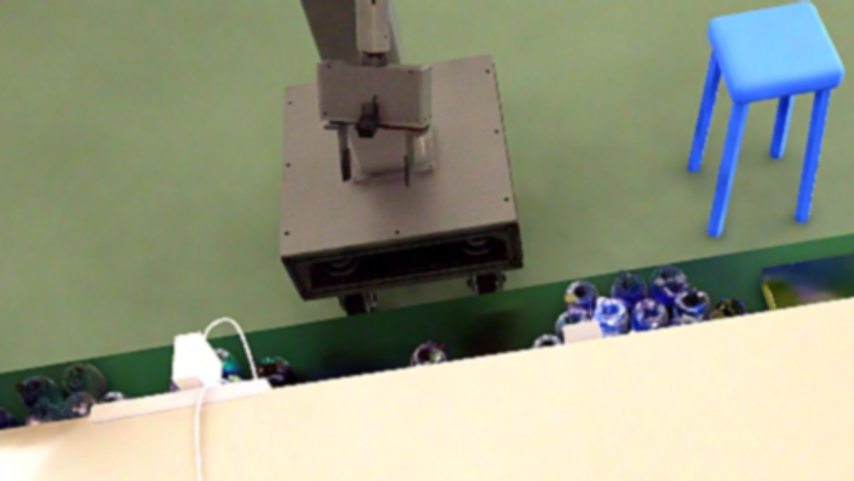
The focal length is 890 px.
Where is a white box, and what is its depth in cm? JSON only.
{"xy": [195, 374], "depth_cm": 79.2}
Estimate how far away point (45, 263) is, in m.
2.527
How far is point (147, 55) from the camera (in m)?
2.953
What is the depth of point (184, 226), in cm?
254.1
